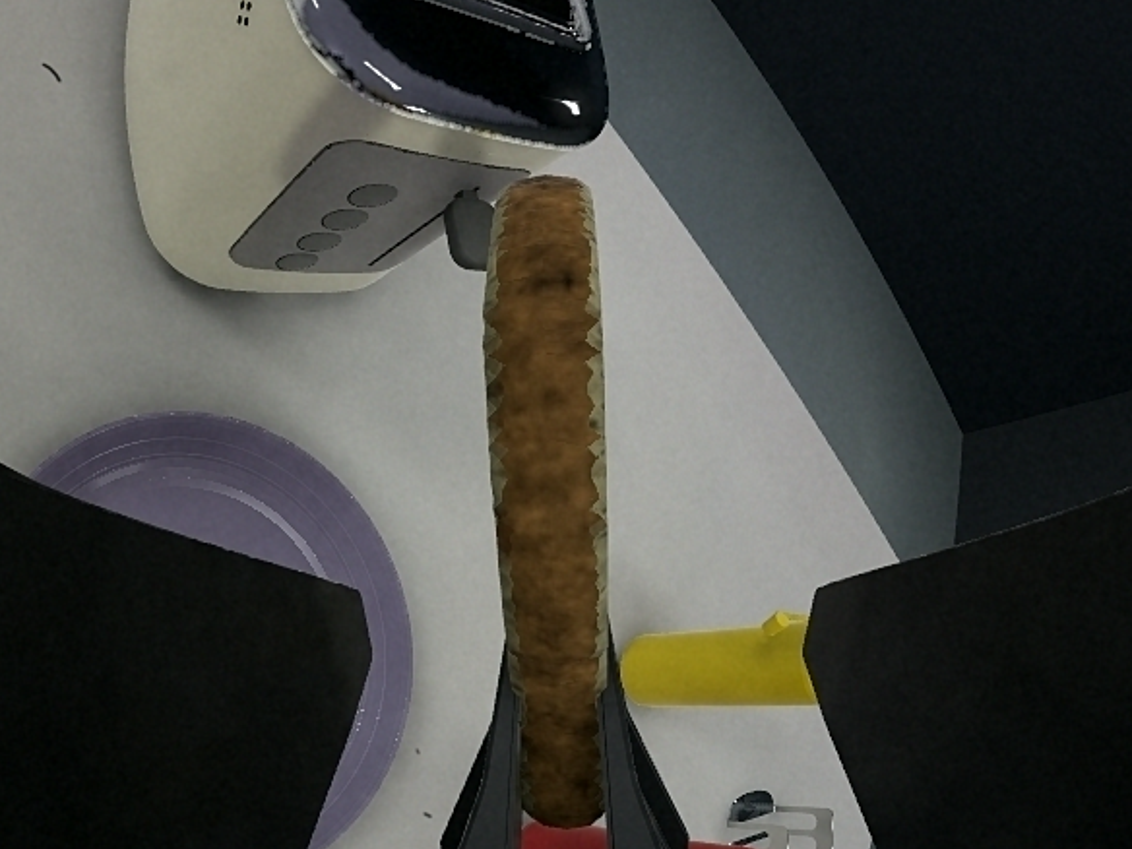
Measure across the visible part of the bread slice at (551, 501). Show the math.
Real size ≈ 2.0 cm
Opposite edges: (492, 504), (606, 499)
Size in the image = √((606 - 492)² + (504 - 499)²) = 114 px
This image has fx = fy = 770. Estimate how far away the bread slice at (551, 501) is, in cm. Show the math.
Distance from the camera = focal length × real size / size in the image = 770 × 2.0 / 114 = 13.5 cm
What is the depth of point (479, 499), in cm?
42.1
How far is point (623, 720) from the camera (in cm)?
15.4
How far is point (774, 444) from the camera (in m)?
0.667
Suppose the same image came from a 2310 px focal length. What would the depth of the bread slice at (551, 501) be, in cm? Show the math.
Distance from the camera = focal length × real size / size in the image = 2310 × 2.0 / 114 = 40.5 cm
